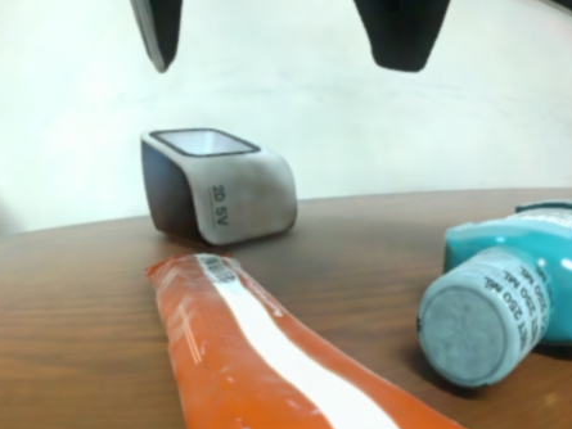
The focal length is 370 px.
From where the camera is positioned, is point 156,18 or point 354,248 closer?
point 156,18

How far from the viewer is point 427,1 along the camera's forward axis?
7.4 cm

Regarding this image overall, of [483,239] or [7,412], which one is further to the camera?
[483,239]

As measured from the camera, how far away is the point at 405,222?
301 mm

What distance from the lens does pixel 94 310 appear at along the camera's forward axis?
147 mm

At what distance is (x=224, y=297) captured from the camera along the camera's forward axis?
10.7 cm

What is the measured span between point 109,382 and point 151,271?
0.262 ft

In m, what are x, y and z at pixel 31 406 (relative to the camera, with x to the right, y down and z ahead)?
(-0.072, 0.054, 0.076)

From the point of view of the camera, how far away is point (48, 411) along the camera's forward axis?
7.5 cm

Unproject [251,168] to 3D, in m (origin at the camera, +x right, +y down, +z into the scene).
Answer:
(-0.025, -0.033, 0.261)

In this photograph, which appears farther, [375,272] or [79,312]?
[375,272]

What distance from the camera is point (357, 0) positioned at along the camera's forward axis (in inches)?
3.68

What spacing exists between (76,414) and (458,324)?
0.10 m

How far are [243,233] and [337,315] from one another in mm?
129

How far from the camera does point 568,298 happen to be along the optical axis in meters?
0.08

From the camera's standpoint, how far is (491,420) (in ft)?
0.23

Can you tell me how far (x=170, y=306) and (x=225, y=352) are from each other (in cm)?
4.5
